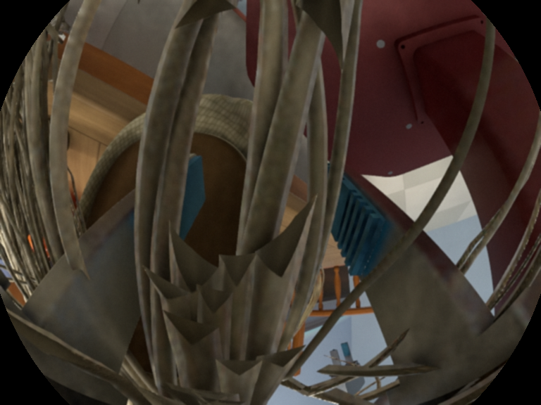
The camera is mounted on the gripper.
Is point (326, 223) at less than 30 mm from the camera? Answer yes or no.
No
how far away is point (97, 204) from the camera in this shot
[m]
0.135
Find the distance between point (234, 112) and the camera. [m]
0.145
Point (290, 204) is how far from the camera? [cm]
38.0
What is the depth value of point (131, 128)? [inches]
6.3
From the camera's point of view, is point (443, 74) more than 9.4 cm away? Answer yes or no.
Yes
